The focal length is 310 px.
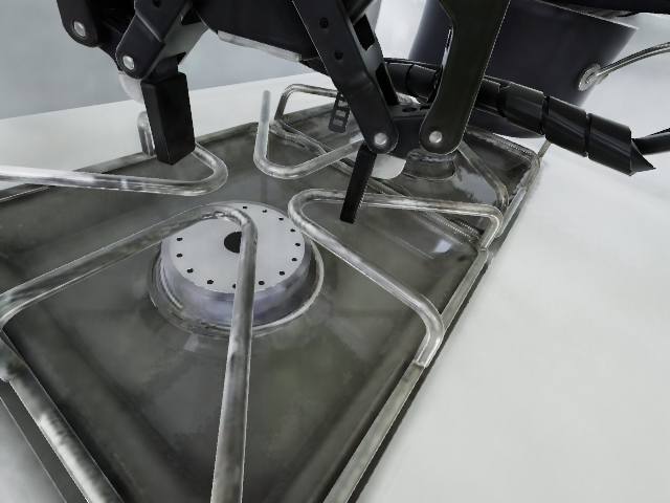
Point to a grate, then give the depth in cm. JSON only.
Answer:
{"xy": [23, 387], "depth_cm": 10.2}

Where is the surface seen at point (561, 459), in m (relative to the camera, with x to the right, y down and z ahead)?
(0.089, 0.082, 0.123)

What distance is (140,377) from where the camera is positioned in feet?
0.442

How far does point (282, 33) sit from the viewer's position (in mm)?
102

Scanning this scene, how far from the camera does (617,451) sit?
0.129 meters

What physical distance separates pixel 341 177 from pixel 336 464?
0.628ft

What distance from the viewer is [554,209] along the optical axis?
0.901 feet

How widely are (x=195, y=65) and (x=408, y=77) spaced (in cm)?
26.9

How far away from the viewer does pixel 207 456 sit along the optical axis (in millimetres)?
120

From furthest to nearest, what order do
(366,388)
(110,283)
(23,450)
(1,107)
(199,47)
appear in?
(199,47) > (1,107) > (110,283) > (366,388) > (23,450)

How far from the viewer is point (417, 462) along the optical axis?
0.113 meters

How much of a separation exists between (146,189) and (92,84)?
0.632 feet

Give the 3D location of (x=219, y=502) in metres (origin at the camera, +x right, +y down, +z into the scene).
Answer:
(-0.025, 0.054, 0.068)

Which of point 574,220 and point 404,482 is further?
point 574,220

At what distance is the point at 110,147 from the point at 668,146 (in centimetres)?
28.1

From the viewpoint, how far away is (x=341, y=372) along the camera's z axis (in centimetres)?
15.3

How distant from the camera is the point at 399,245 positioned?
0.229 m

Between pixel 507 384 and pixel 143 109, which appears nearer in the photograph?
pixel 507 384
